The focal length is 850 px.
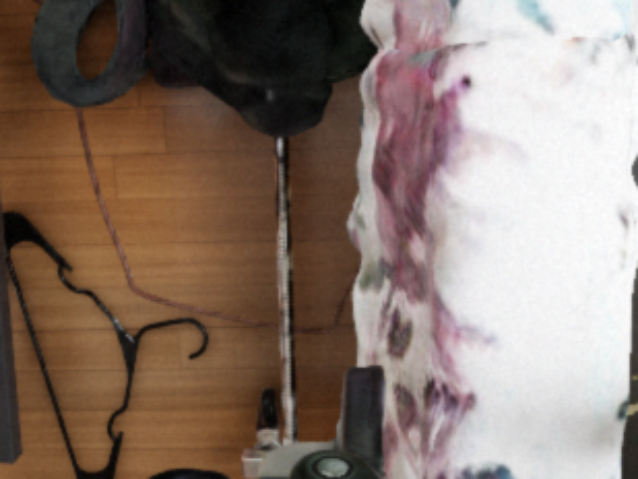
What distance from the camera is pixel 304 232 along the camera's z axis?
41.71 inches

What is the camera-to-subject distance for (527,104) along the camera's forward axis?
0.147 meters

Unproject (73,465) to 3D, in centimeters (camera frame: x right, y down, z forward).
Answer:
(-33.3, 30.6, 115.4)

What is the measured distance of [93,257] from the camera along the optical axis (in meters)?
1.085

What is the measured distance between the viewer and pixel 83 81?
0.965 meters

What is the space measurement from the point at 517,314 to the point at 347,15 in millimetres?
791

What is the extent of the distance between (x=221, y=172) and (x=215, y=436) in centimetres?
35.8

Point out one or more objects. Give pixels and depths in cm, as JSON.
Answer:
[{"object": "white patterned cloth", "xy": [531, 104], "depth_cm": 14.7}, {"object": "clothes rack", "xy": [271, 426], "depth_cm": 104.3}, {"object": "hanger", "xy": [19, 232], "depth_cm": 107.9}]

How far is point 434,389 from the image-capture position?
168mm

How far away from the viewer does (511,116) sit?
149 mm

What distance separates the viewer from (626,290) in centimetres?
16.2

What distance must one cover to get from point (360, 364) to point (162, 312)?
2.909 ft

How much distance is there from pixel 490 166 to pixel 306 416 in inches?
39.42

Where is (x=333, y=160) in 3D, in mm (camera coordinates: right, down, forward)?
(18, -97, 1035)

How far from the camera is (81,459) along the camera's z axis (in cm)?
115.8
